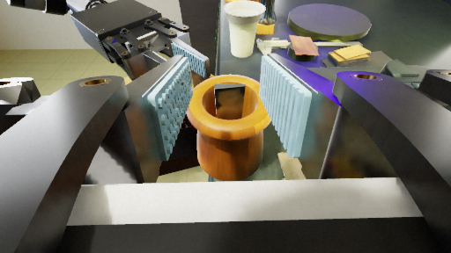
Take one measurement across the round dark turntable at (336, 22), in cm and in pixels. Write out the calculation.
Physical size: about 19.2 cm
Edges: (287, 20), (370, 24)
Size in the image = sqrt((370 - 287)^2 + (24 - 20)^2) = 83 px
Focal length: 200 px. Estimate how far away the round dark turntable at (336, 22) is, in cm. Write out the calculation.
Depth = focal length * physical size / size in the image = 200 * 19.2 / 83 = 46.3 cm
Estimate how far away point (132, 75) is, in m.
0.236
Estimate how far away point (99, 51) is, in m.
0.284
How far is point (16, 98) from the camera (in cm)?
3.9
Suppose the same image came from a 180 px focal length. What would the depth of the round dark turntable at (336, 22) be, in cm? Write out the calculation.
Depth = focal length * physical size / size in the image = 180 * 19.2 / 83 = 41.6 cm
